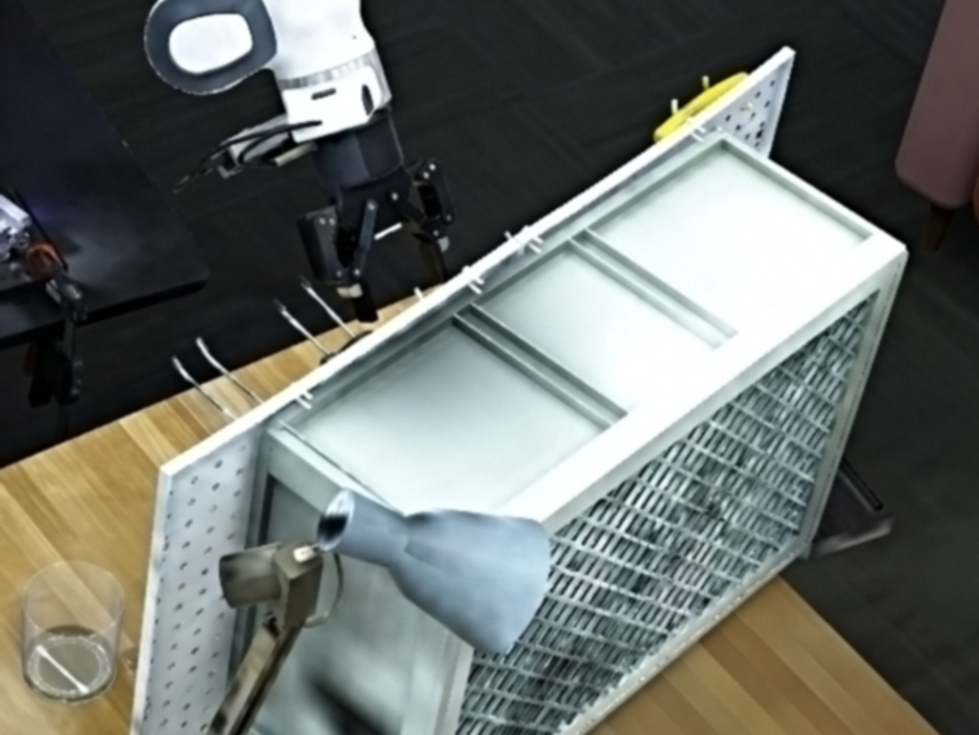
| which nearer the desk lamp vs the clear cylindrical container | The desk lamp |
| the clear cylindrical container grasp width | 0.08 metres |
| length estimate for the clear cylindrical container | 0.12 metres |
